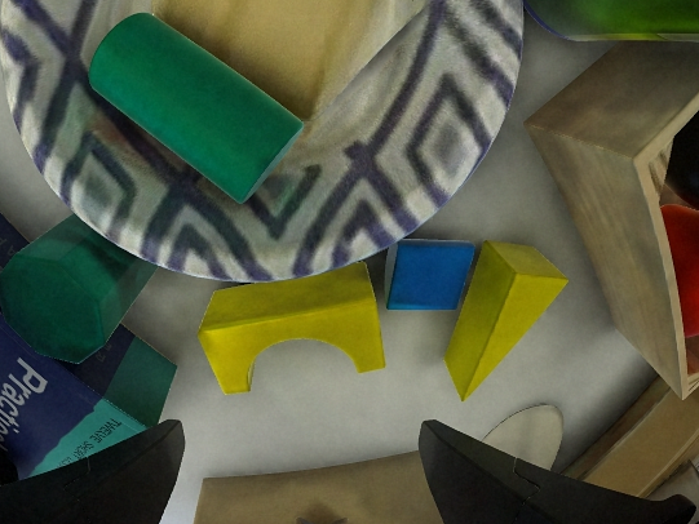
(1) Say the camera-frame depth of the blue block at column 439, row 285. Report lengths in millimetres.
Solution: 147 millimetres
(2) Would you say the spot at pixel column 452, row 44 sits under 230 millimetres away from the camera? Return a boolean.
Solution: true
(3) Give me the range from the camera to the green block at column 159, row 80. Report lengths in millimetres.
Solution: 89 millimetres
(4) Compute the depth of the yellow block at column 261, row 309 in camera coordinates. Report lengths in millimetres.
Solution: 135 millimetres
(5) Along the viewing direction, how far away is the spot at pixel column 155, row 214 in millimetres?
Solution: 108 millimetres
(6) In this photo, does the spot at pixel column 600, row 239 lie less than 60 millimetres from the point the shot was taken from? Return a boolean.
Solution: false
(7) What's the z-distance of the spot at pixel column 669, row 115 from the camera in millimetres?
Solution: 80 millimetres
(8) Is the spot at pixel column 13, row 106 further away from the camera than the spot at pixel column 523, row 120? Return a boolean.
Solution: false
